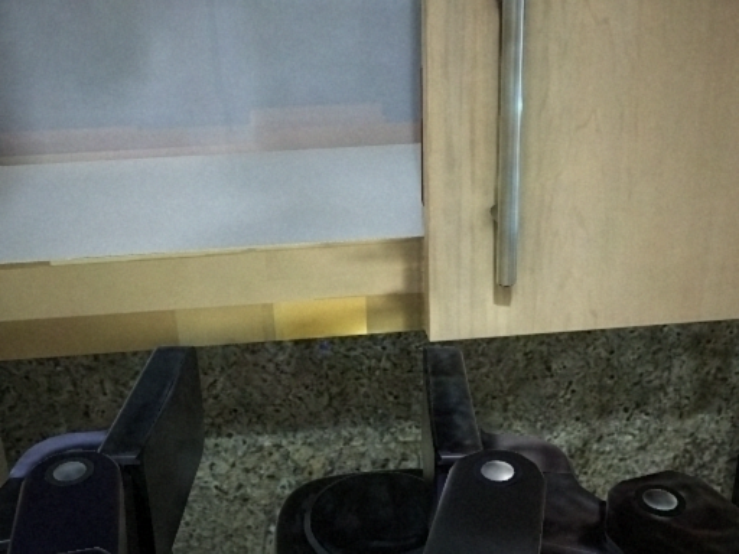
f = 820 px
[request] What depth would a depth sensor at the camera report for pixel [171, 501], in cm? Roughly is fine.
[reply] 13
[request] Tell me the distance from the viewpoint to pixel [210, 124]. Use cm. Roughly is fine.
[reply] 77
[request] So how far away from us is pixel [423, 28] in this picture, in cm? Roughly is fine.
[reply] 48
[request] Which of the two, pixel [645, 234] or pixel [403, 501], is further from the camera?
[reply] pixel [403, 501]
